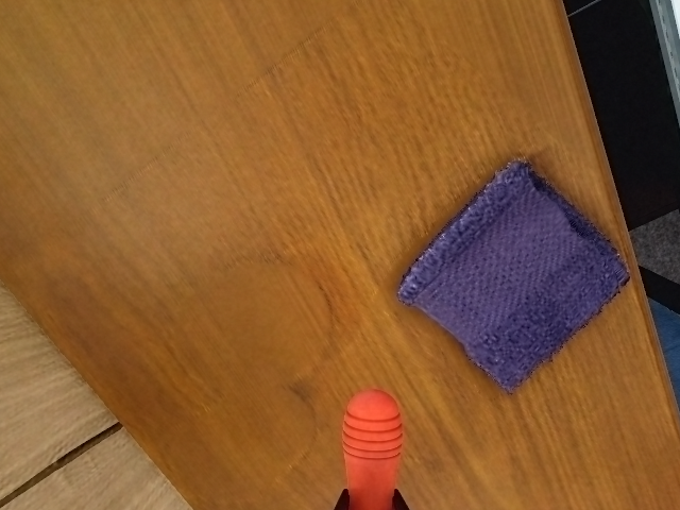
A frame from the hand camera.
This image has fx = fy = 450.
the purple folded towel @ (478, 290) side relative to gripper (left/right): Right
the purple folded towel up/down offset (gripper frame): Up: 0.090 m
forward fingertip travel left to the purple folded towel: 0.072 m
